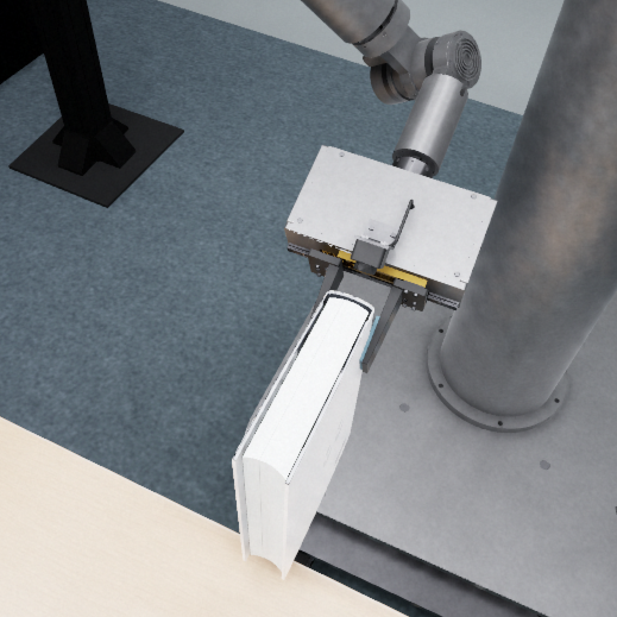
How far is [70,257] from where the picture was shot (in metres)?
1.59

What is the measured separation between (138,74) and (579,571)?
5.627 feet

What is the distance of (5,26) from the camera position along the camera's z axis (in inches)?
72.71

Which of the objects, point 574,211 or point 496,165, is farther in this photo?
point 496,165

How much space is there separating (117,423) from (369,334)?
935 millimetres

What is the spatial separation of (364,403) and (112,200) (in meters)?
1.00

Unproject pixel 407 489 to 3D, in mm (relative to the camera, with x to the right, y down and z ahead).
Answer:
(120, 219, 866)

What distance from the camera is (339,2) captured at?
565 mm

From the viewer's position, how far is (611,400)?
3.124 feet

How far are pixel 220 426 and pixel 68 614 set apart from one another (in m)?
0.76

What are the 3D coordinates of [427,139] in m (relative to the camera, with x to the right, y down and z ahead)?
(0.099, -0.140, 0.583)

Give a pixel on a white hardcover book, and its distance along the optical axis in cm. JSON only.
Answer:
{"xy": [287, 484], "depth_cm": 43.8}

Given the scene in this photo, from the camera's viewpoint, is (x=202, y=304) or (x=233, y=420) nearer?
(x=233, y=420)

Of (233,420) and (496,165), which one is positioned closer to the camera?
(233,420)

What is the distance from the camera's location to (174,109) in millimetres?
1909

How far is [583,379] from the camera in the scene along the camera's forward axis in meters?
0.97

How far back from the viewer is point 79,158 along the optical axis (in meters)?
1.72

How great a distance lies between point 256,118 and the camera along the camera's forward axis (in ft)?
6.25
